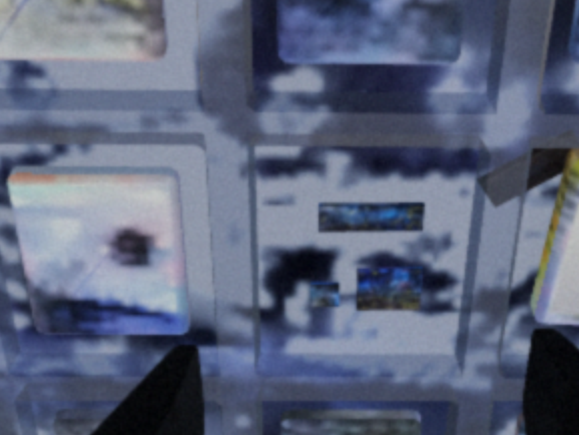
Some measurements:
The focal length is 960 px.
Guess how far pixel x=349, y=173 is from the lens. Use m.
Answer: 0.151 meters.
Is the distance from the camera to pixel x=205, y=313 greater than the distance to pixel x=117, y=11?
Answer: Yes.
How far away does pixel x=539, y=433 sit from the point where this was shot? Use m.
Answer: 0.121 meters.
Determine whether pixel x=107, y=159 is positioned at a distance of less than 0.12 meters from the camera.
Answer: No.
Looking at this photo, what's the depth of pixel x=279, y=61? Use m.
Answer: 0.141 meters.
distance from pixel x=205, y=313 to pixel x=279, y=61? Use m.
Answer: 0.050 meters.
